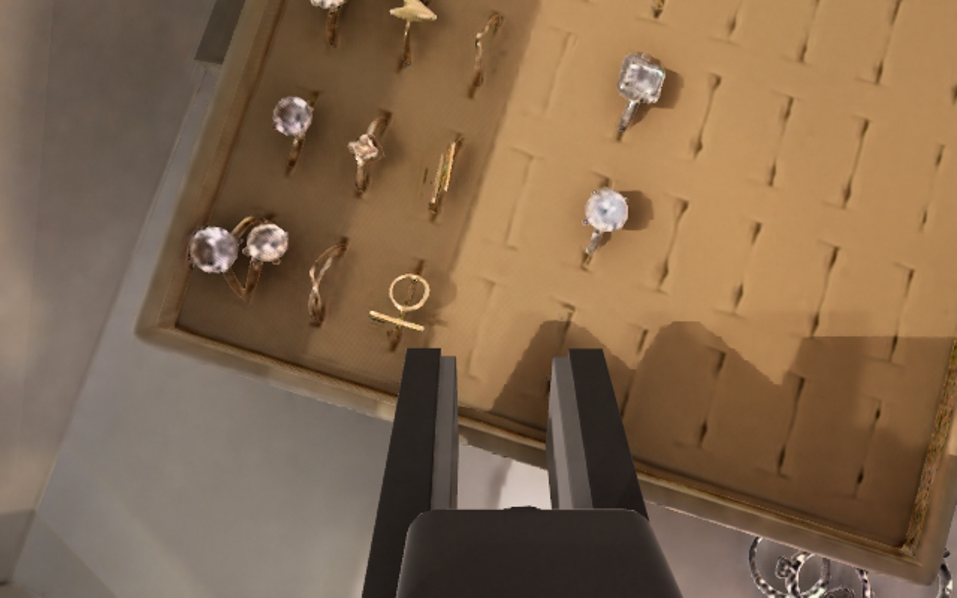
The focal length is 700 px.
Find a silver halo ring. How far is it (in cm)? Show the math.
Pixel: (648, 76)
Endpoints: (627, 126), (647, 53)
Apparent size = sqrt((647 - 627)^2 + (126 - 53)^2) = 76 px
True size: about 1.9 cm
Distance from the camera = focal length * true size / apparent size = 700 * 1.9 / 76 = 17.5 cm
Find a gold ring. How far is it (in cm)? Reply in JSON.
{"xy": [408, 11], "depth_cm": 17.5}
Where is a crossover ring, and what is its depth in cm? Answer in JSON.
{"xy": [331, 259], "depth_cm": 17.0}
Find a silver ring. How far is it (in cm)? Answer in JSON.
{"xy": [755, 541], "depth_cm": 19.6}
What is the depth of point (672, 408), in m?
0.172
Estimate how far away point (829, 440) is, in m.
0.170
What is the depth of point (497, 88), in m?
0.181
